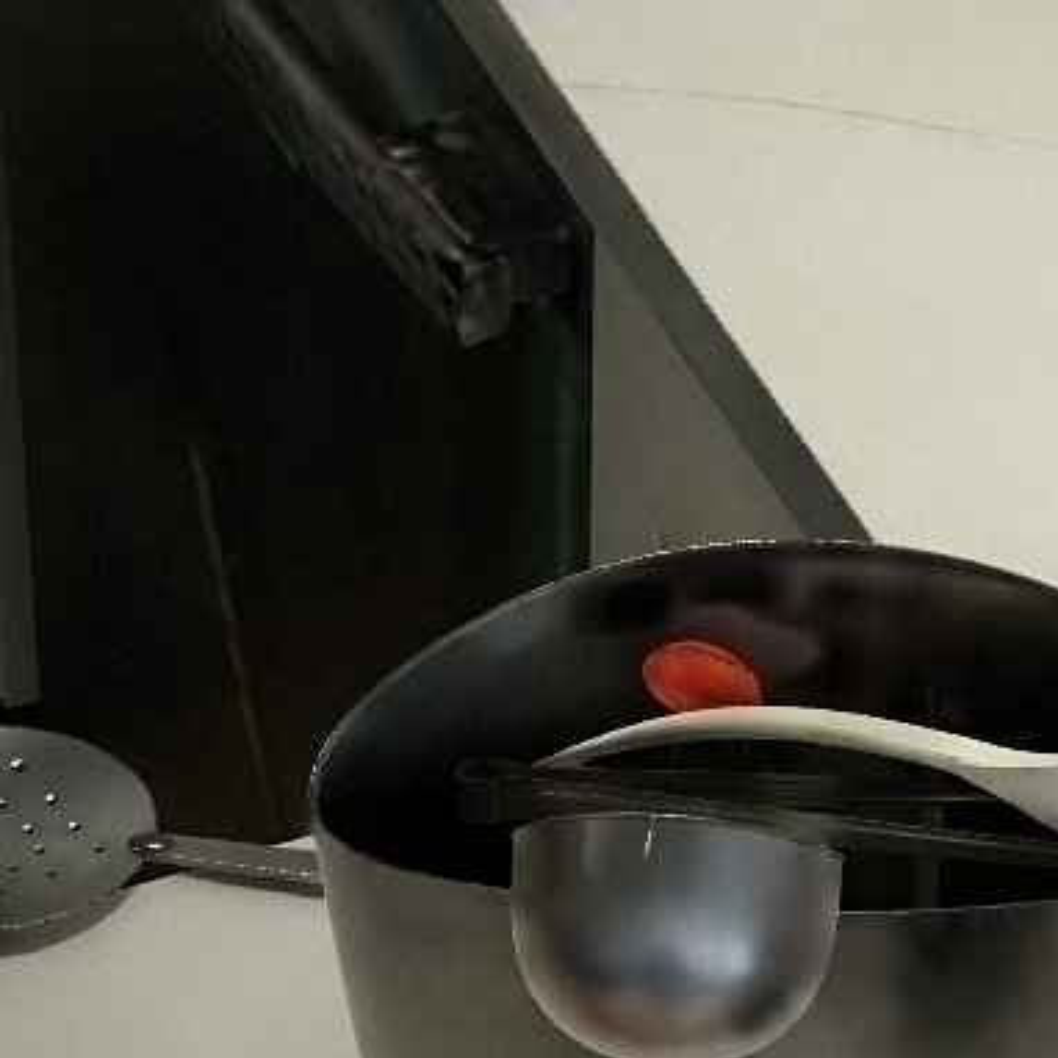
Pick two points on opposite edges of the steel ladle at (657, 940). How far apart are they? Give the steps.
Actual span ≈ 6.1 cm
Endpoints: (512, 932), (830, 950)
Span in the image = √((830 − 512)² + (950 − 932)²) = 319 px
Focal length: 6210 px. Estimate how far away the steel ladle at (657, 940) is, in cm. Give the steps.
Depth = focal length × actual span / span in the image = 6210 × 6.1 / 319 = 118.7 cm
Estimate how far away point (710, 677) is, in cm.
133.7
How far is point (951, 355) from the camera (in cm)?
163.8
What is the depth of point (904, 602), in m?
1.35
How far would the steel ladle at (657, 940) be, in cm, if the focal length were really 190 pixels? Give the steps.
Depth = focal length × actual span / span in the image = 190 × 6.1 / 319 = 3.6 cm
